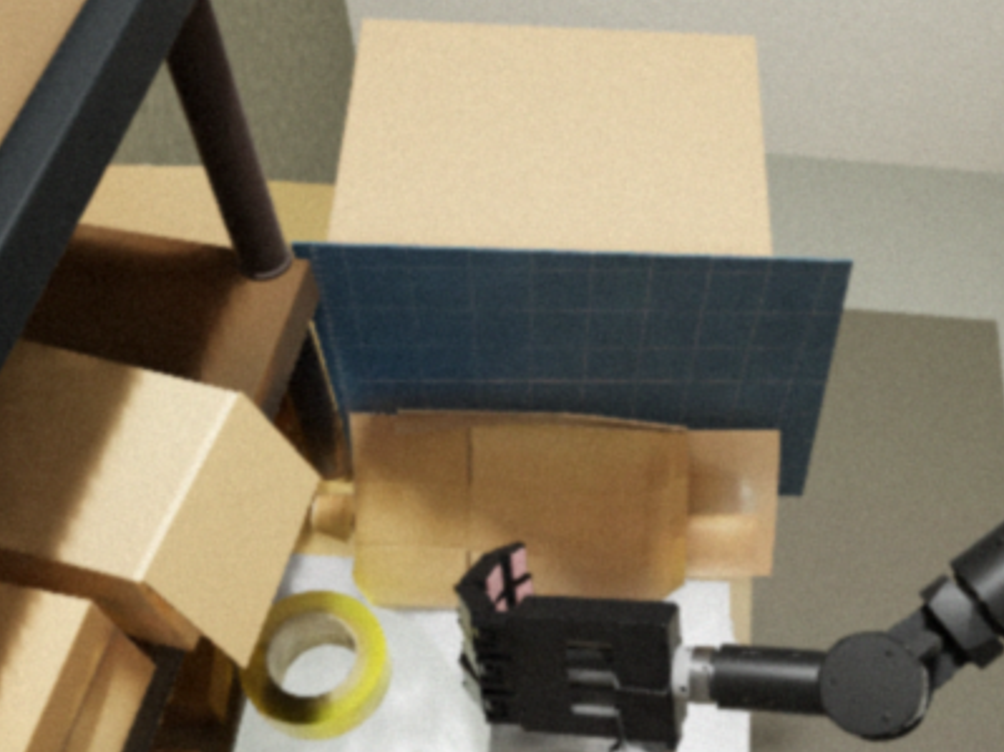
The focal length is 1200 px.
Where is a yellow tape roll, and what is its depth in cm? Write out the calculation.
Location: (358, 622)
Edges: (286, 734), (353, 599)
Size in the image = √((353 - 286)² + (734 - 599)²) = 151 px
Physical size ≈ 12.8 cm
Distance = focal length × physical size / size in the image = 1200 × 12.8 / 151 = 101.7 cm
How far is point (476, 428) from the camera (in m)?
1.100
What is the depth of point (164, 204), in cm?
103.8
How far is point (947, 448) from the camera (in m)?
2.177
